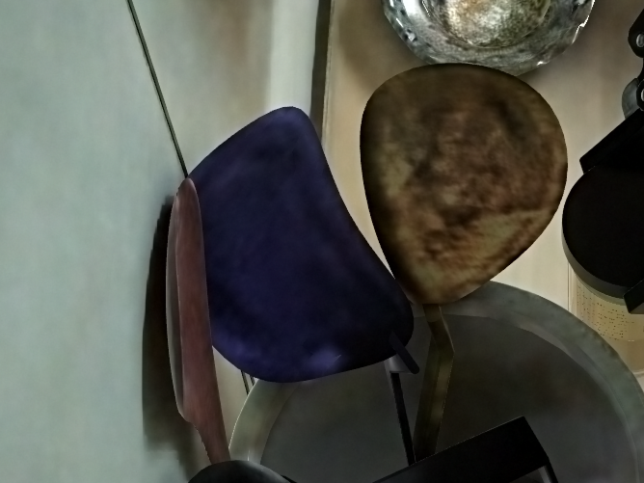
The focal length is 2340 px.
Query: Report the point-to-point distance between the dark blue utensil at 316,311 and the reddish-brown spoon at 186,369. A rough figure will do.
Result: 7 centimetres
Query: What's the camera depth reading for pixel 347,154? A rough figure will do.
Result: 98 centimetres
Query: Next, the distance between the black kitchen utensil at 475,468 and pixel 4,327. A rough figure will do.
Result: 29 centimetres
